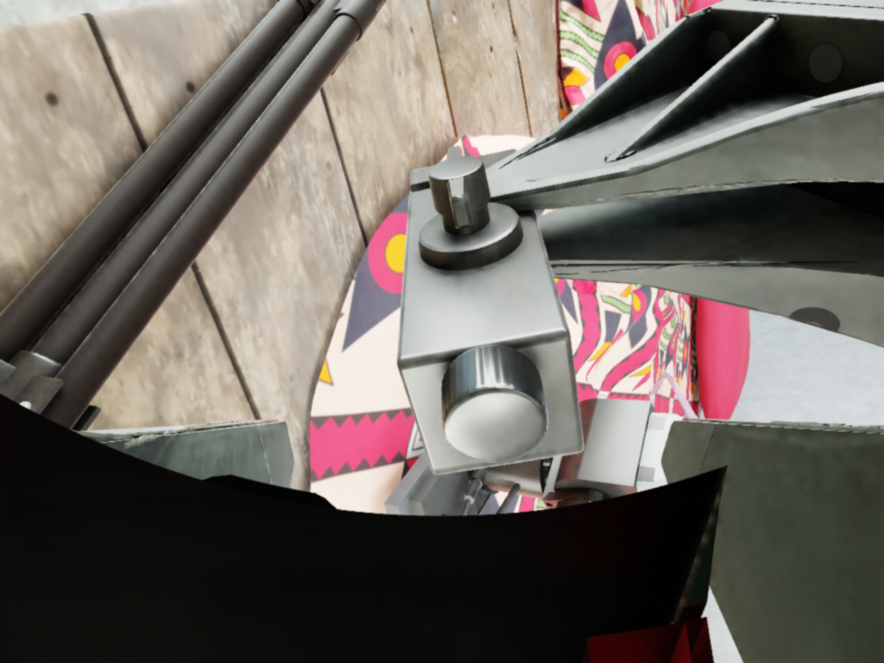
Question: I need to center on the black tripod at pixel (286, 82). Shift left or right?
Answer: Easy: left.

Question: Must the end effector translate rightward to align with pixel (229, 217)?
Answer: No.

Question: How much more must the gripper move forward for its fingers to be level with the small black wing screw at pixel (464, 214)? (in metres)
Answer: 0.023 m more.

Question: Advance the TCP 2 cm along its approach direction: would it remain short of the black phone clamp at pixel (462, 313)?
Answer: No.

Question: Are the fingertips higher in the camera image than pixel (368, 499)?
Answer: Yes.

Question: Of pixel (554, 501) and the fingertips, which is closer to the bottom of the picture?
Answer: Pixel (554, 501) is closer to the bottom edge than the fingertips.

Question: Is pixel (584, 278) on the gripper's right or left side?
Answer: It's right for pixel (584, 278).

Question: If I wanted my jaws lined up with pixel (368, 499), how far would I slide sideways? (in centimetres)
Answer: 6.0 cm to the left, roughly.

